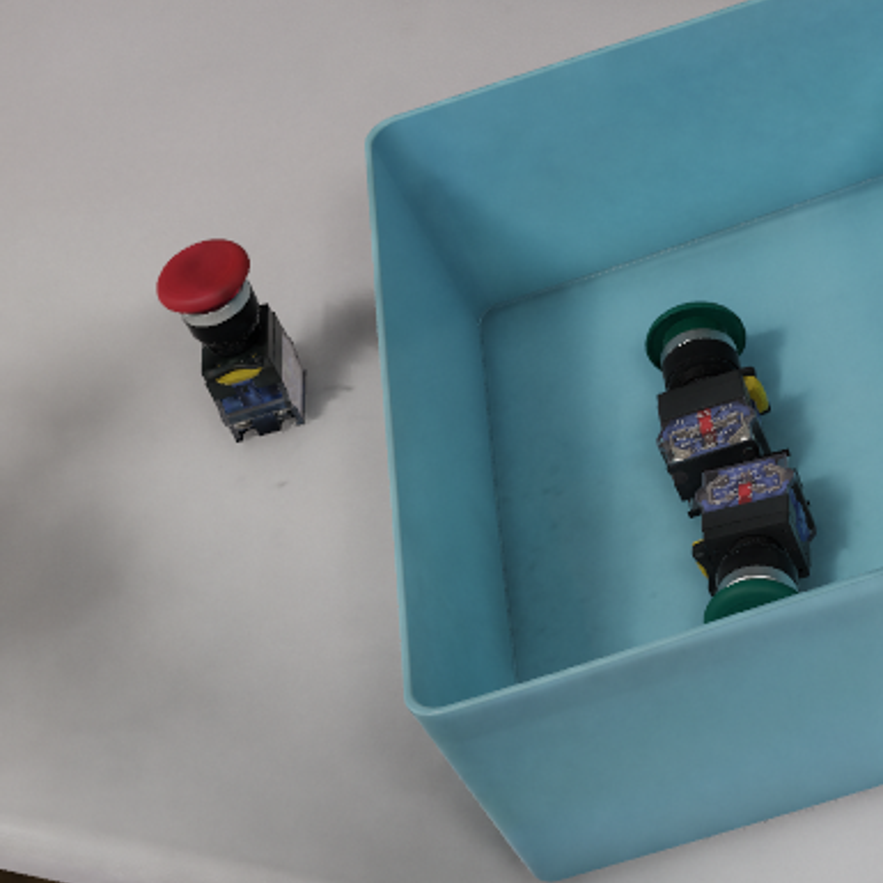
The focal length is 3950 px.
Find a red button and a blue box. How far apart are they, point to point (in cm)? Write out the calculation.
Red button: at (260, 352), depth ~ 153.2 cm
Blue box: at (521, 335), depth ~ 155.2 cm
Gap across the image ~ 10.0 cm
Depth gap = 155.2 - 153.2 = 2.0 cm
Distance = sqrt(gap across the image**2 + depth gap**2) = sqrt(10.0**2 + 2.0**2) = 10.2 cm
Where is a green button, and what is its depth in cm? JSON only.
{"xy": [753, 535], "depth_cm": 138.9}
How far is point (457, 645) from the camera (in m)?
1.357
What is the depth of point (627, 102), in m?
1.509
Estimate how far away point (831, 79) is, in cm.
151.2
